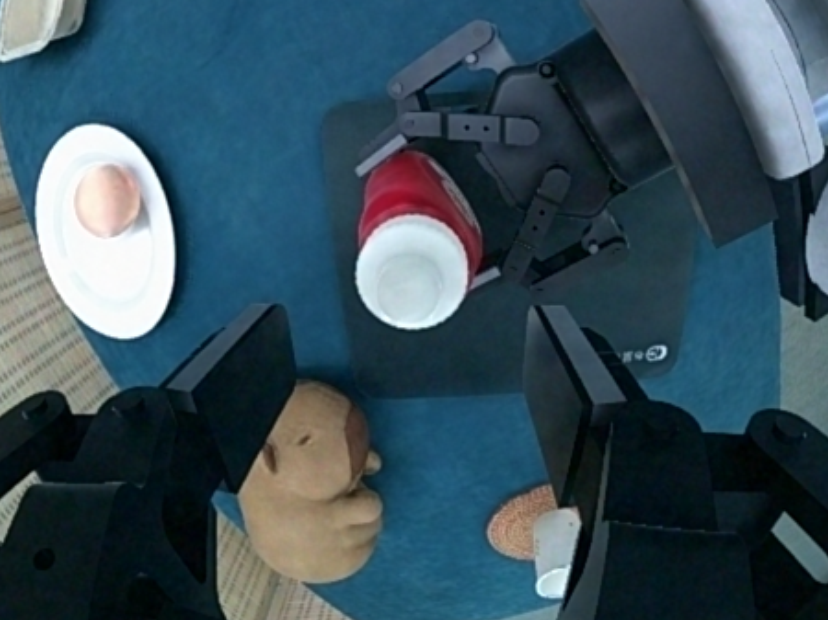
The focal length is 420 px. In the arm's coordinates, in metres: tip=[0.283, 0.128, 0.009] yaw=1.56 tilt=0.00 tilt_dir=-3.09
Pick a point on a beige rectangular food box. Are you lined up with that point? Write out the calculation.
Beige rectangular food box: at (57, 15)
Spot straight below the gripper: (414, 293)
Gap right in the picture ~ -0.317 m
Gap up in the picture ~ 0.186 m
Picture right, in the arm's axes = (cos(yaw), sin(yaw)) = (cos(1.56), sin(1.56)) = (0.011, 1.000)
Picture up, in the arm's axes = (-sin(yaw), cos(yaw)) = (-1.000, 0.011)
Move = gap right * picture right + gap up * picture up = -0.317 * (0.011, 1.000) + 0.186 * (-1.000, 0.011) = (-0.189, -0.315) m
Goal = tip + move = (0.283, 0.128) + (-0.189, -0.315) = (0.094, -0.187) m
Length of the move = sqrt((-0.189)**2 + (-0.315)**2) = 0.367 m
Lined up (within 0.02 m)? 0.367 >= 0.02, so no
